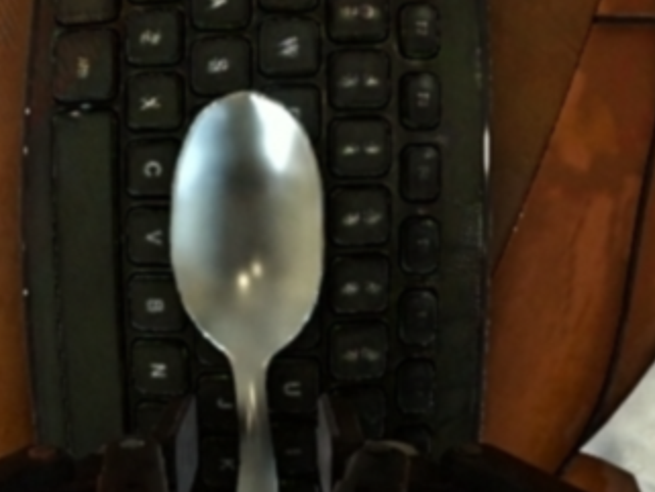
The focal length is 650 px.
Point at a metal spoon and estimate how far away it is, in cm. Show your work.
Pixel: (227, 178)
Endpoints: (187, 310), (312, 310)
Size in pixels = 312 - 187 = 125 px
Physical size ≈ 3.3 cm
Depth = focal length * physical size / size in pixels = 650 * 3.3 / 125 = 17.2 cm
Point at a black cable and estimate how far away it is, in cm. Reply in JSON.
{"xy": [615, 362], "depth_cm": 19.8}
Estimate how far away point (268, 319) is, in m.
0.174
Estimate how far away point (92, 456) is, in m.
0.135
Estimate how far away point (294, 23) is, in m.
0.171
